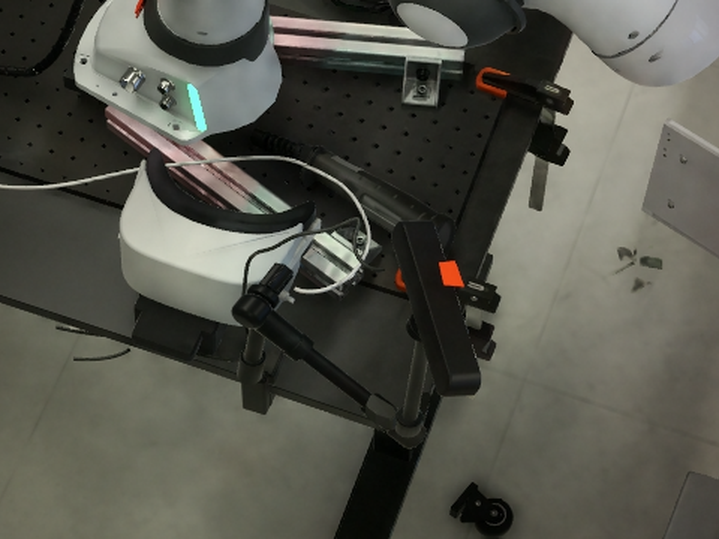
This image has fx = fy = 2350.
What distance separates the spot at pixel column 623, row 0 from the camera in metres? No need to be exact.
2.0 metres from the camera.
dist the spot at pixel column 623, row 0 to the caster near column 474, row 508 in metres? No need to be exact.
roughly 1.3 metres
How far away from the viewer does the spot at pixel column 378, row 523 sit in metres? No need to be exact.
I'd estimate 3.1 metres.
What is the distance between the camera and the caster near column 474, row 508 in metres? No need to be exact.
Close to 3.1 metres.
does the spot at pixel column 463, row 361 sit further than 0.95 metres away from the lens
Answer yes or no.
Yes.
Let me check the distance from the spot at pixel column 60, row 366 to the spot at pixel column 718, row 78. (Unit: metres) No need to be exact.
Somewhere around 1.1 metres.
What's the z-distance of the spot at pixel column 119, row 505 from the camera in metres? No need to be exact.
Close to 3.2 metres.
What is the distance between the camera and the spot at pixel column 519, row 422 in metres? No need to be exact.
3.2 metres, roughly.
